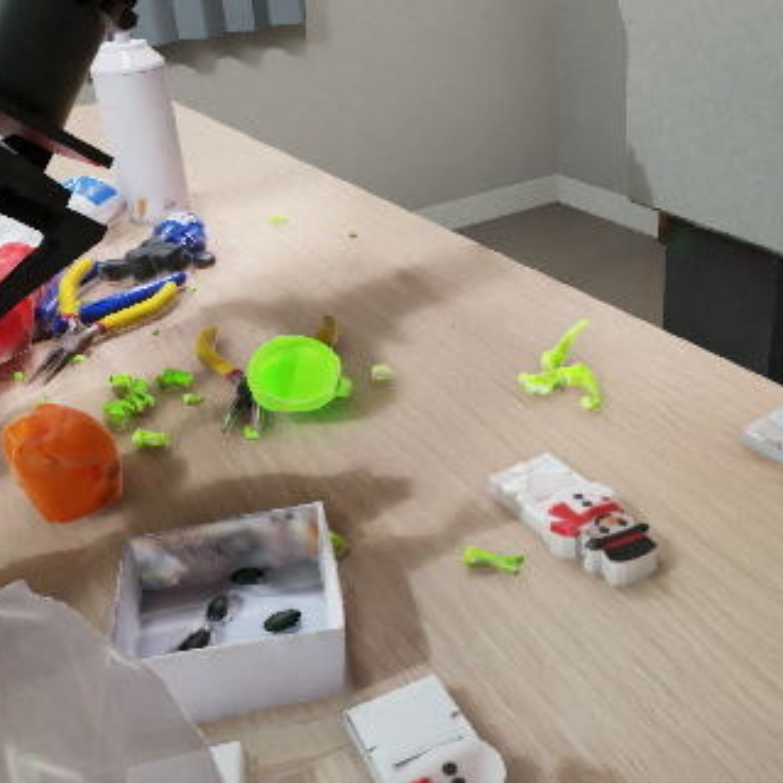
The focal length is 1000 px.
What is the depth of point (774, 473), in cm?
41.3
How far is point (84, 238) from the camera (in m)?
0.417
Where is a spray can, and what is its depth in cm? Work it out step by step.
Location: (145, 152)
Edge pixels: (107, 142), (177, 129)
Apparent size = sqrt((177 - 107)**2 + (142 - 129)**2) = 71 px
Actual size ~ 5.2 cm
Depth = focal length * actual size / apparent size = 1000 * 5.2 / 71 = 73.2 cm
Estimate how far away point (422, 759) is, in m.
0.280
